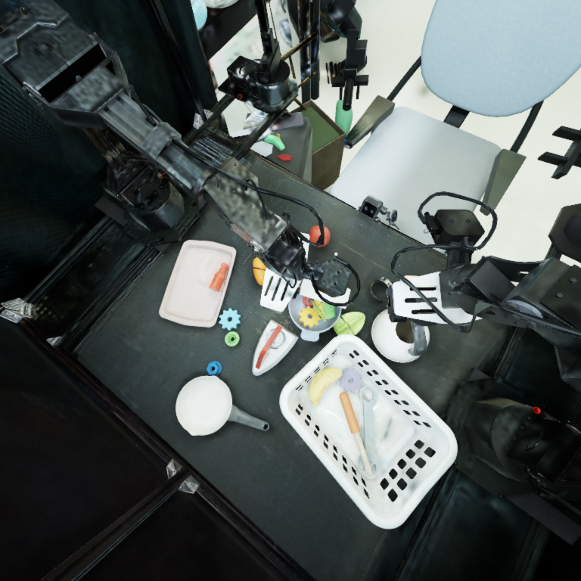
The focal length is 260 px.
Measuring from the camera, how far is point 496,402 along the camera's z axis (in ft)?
1.603

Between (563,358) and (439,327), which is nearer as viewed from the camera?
(563,358)

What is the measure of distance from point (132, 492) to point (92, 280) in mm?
522

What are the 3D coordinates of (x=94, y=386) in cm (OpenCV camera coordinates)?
(-45.3, 22.1, 59.6)

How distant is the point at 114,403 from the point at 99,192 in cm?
59.8

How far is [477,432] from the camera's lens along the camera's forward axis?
18.70 inches

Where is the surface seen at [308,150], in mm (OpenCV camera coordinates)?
(71, -557, 1024)

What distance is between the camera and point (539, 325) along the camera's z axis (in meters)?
0.215

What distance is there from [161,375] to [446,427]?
59.4 centimetres

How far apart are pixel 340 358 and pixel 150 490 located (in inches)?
17.02

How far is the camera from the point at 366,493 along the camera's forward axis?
51.5 centimetres

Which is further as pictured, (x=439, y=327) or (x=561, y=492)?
(x=439, y=327)

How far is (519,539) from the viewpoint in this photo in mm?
481

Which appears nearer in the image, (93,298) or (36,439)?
(36,439)

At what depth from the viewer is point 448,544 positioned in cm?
48.5

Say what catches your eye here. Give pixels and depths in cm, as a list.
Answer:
- white basket (402, 438): 53.5 cm
- white frying pan (203, 396): 57.9 cm
- toy wrench (371, 438): 52.8 cm

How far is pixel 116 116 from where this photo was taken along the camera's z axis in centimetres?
30.7

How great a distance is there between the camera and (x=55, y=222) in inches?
26.37
